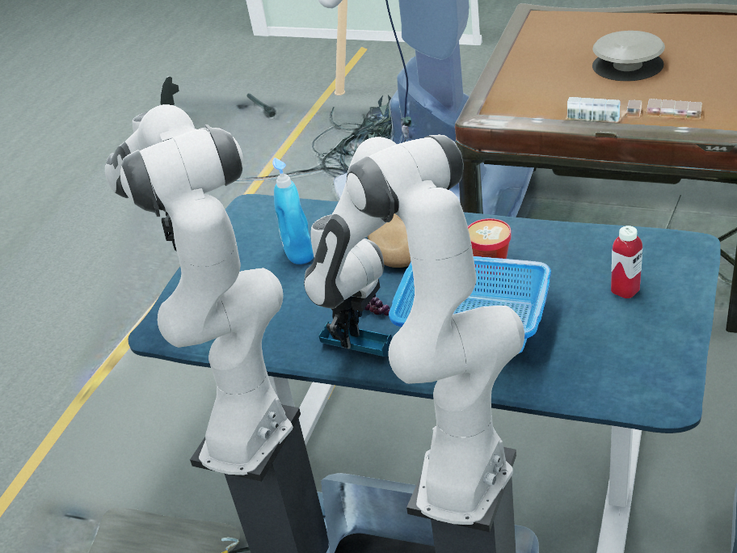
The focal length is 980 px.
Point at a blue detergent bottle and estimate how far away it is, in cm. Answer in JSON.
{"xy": [296, 242], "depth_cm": 259.3}
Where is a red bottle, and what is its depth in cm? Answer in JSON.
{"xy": [624, 251], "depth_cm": 230.4}
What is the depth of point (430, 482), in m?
1.915
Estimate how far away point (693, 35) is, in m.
3.445
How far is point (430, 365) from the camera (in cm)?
175.3
